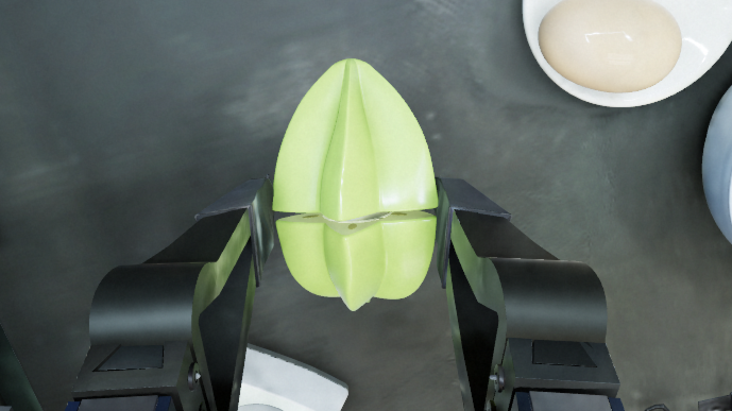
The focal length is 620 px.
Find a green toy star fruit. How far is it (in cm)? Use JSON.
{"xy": [328, 155], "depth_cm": 18.2}
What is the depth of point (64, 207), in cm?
31.1
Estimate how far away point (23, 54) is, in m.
0.28
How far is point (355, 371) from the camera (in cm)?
35.0
